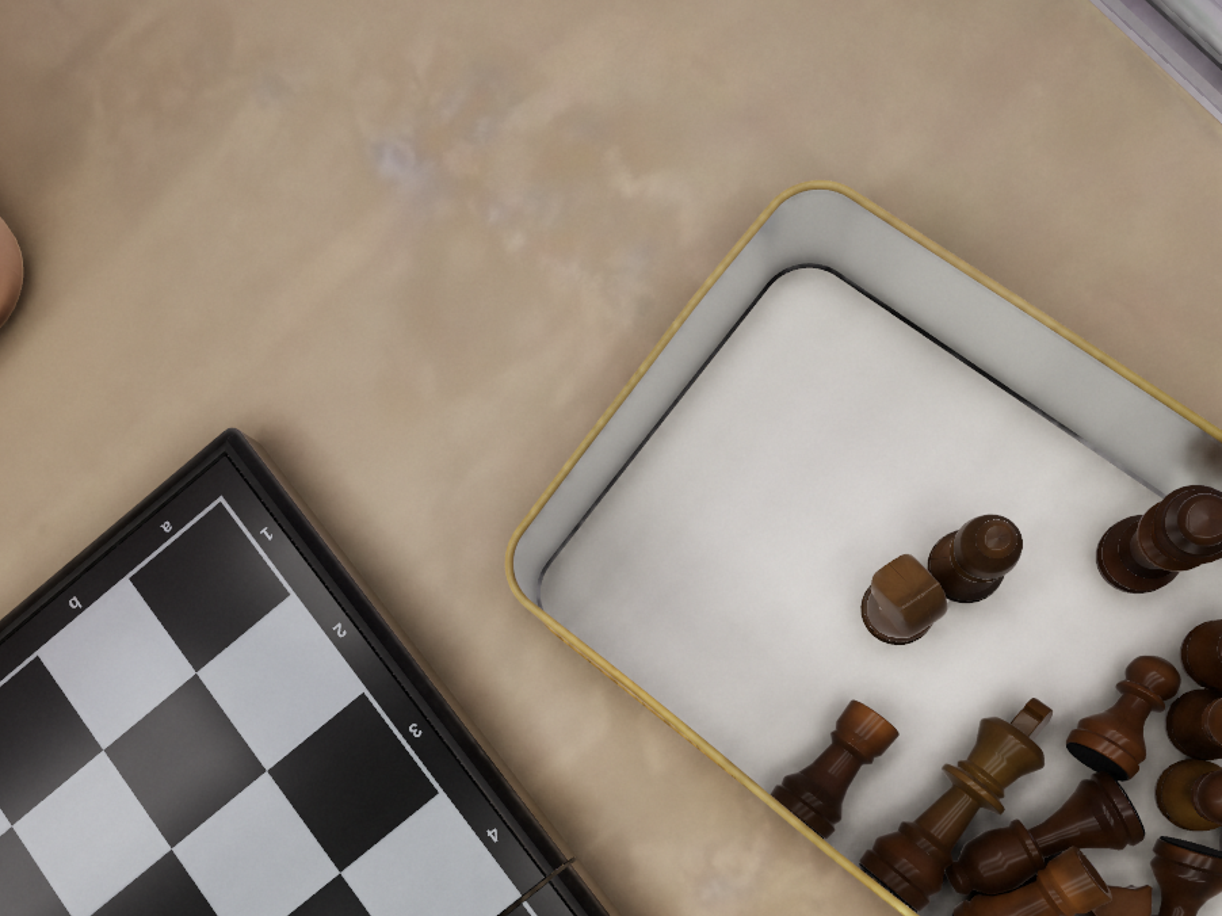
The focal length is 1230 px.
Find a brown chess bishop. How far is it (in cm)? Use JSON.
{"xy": [1091, 820], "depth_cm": 27.1}
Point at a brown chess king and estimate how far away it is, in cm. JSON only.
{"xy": [989, 767], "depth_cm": 27.7}
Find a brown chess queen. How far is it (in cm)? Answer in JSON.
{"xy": [1133, 545], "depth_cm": 27.3}
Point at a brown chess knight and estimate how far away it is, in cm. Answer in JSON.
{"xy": [888, 611], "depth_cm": 27.2}
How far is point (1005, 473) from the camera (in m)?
0.296
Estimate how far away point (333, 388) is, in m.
0.334
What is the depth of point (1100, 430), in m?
0.282
